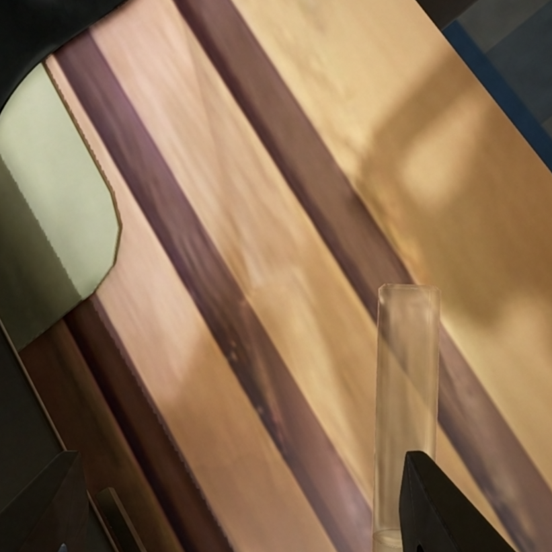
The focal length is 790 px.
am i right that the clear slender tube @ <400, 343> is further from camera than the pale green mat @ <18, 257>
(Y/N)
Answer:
N
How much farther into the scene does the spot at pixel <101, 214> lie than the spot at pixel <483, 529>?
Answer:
About 11.7 cm.
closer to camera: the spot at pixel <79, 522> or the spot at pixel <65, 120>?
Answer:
It's the spot at pixel <79, 522>.
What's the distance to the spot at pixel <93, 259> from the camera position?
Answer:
22.2 cm from the camera.
